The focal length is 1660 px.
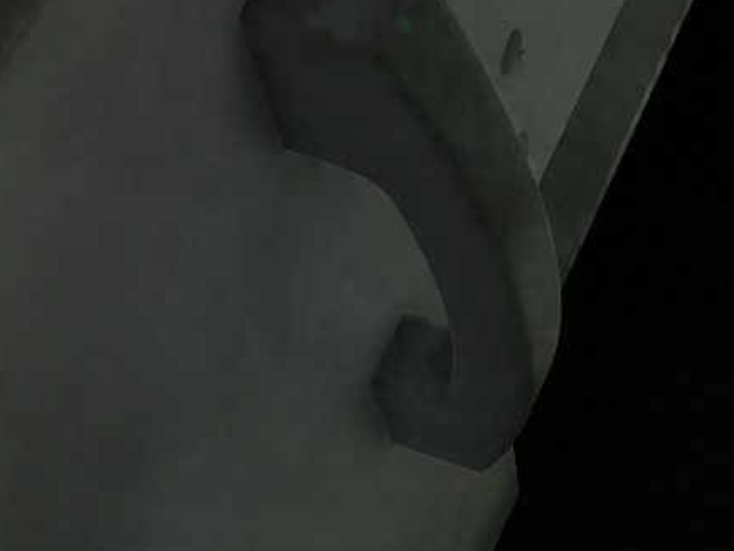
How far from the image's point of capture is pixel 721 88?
0.541m

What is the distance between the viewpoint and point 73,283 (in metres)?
0.156

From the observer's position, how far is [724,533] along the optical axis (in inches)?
17.67

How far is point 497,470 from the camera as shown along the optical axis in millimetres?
379

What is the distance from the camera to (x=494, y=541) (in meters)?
0.407

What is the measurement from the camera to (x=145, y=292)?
171 mm

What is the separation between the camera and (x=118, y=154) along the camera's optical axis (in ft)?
0.511

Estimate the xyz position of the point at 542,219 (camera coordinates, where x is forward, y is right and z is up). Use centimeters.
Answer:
(20.3, 2.1, 0.7)

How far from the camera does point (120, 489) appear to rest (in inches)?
7.16

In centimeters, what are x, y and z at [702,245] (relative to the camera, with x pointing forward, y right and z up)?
(49.5, 10.1, 0.9)

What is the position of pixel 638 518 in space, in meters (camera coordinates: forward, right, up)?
(0.453, 0.075, -0.067)

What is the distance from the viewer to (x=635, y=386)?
1.540ft

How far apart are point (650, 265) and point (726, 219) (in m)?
0.038
